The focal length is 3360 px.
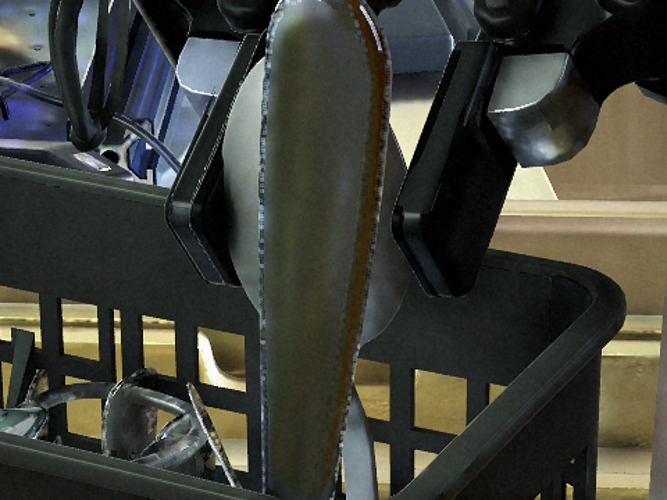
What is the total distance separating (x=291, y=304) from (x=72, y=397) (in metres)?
0.142

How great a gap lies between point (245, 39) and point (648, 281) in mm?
552

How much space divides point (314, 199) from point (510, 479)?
9.4cm

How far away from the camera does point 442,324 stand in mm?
566

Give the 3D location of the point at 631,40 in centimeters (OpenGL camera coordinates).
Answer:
(4.7, 3.3, -53.3)

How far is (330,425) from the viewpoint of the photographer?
0.468 meters

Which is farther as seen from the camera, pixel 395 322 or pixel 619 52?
pixel 395 322

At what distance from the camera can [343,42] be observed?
422 mm

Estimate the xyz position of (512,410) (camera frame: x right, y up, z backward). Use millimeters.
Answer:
(27, -24, -507)

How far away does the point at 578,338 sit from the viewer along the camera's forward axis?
530 millimetres

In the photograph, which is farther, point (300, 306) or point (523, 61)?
point (523, 61)

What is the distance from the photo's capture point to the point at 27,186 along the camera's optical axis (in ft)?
1.957

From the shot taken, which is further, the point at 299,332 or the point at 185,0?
the point at 185,0

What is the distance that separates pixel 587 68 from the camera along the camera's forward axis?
21.01 inches

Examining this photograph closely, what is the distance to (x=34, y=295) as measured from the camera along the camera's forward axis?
1.110 m

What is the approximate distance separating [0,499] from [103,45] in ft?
0.684

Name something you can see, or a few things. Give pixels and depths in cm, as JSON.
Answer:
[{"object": "silver utensil", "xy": [303, 257], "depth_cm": 44.8}]

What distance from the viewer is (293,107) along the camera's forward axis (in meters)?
0.433
